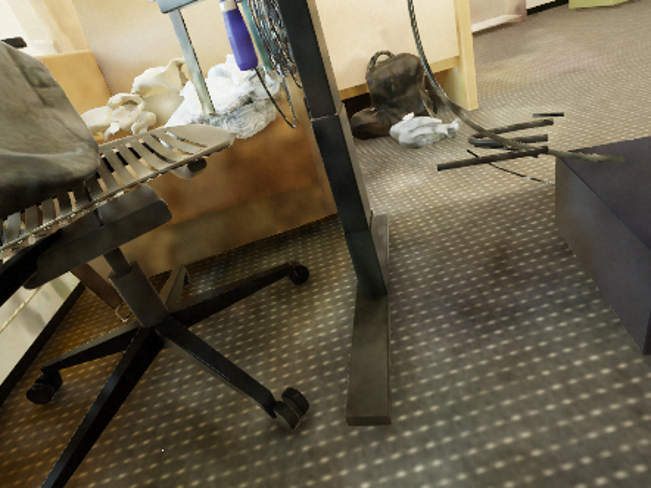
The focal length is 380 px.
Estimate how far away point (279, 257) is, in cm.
104.1
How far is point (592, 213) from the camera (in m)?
0.640
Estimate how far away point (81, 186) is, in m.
0.678
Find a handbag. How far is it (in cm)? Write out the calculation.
Position in the image: (399, 93)
Endpoints: (372, 56), (396, 123)
Size in the image = sqrt((396 - 372)**2 + (123 - 56)**2) = 71 px
True size ~ 29.4 cm
Distance = focal length * true size / size in the image = 380 * 29.4 / 71 = 157.4 cm
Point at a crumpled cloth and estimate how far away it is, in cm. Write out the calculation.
Position in the image: (432, 129)
Endpoints: (390, 131), (459, 131)
Size in the image = 459 - 390 = 69 px
True size ~ 27.4 cm
Distance = focal length * true size / size in the image = 380 * 27.4 / 69 = 150.9 cm
